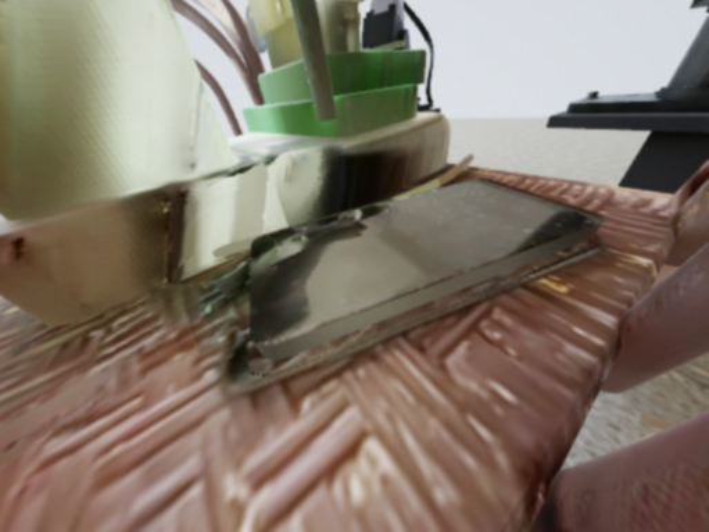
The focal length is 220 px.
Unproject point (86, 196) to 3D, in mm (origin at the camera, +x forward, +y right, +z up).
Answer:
(102, -122, 32)

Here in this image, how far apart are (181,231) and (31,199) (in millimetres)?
53

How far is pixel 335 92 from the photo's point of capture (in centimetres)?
15.8

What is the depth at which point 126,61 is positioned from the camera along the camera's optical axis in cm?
9.4

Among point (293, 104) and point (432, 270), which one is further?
point (293, 104)

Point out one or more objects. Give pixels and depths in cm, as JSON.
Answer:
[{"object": "dark rectangular slab", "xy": [294, 304], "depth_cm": 8.0}]

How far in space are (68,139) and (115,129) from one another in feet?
0.05

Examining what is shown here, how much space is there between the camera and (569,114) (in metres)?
0.26

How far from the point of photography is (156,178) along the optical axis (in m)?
0.11

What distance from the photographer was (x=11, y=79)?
0.08m

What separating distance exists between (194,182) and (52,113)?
50 millimetres

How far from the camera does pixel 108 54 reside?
90 mm

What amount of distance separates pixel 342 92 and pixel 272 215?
0.352ft

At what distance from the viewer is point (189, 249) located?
11.5 centimetres

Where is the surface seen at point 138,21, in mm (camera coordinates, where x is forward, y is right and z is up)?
(91, -89, 101)

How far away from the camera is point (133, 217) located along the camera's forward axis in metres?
0.10

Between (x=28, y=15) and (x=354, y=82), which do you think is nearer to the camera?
(x=28, y=15)

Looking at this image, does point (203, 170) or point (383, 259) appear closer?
point (383, 259)
